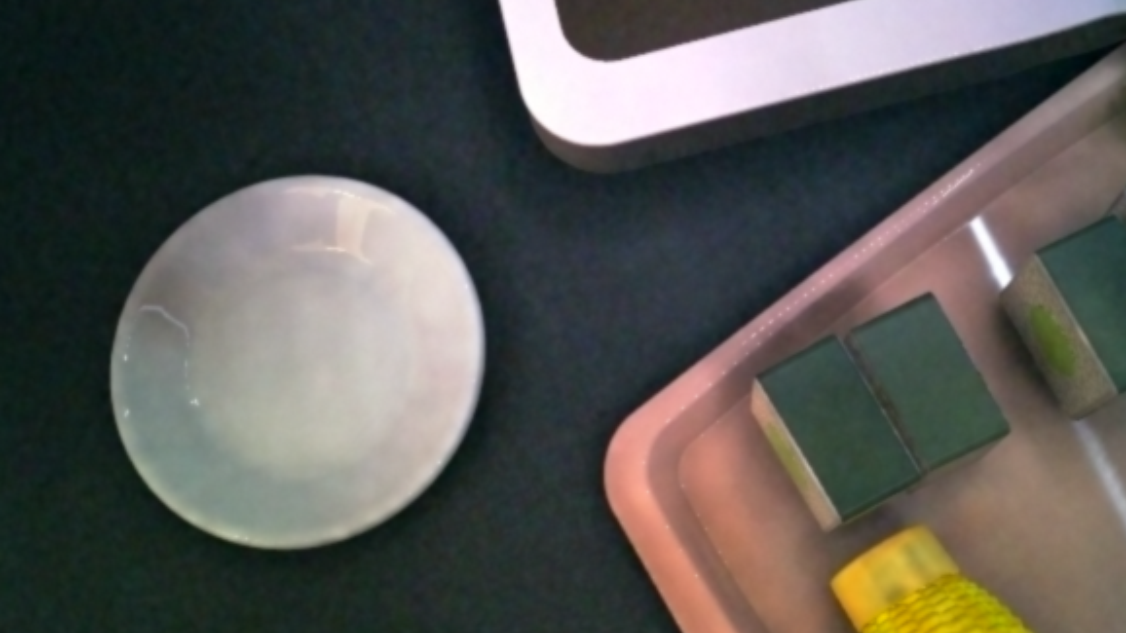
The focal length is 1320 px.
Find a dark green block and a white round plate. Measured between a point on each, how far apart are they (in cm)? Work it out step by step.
Dark green block: at (1091, 322), depth ≈ 28.9 cm
White round plate: at (302, 347), depth ≈ 35.0 cm
Gap in the image plane ≈ 18.5 cm
Depth gap = 35.0 − 28.9 = 6.1 cm
Distance = √(gap in the image plane² + depth gap²) = √(18.5² + 6.1²) = 19.5 cm
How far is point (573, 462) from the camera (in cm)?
33.7
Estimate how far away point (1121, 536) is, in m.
0.313
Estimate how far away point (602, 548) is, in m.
0.331
